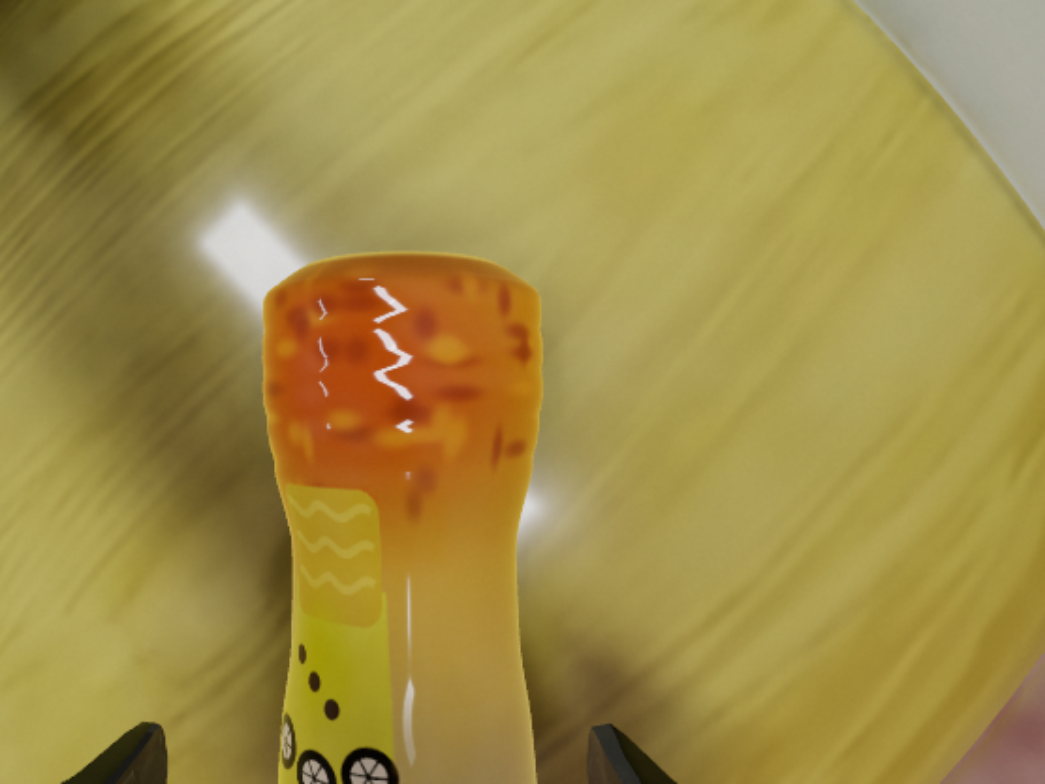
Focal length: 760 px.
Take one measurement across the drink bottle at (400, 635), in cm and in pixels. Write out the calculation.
Real size ≈ 5.2 cm
Endpoints: (291, 635), (518, 635)
Size in the image = 518 - 291 = 227 px
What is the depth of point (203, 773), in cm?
20.9
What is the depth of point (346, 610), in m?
0.154
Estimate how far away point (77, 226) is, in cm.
22.3
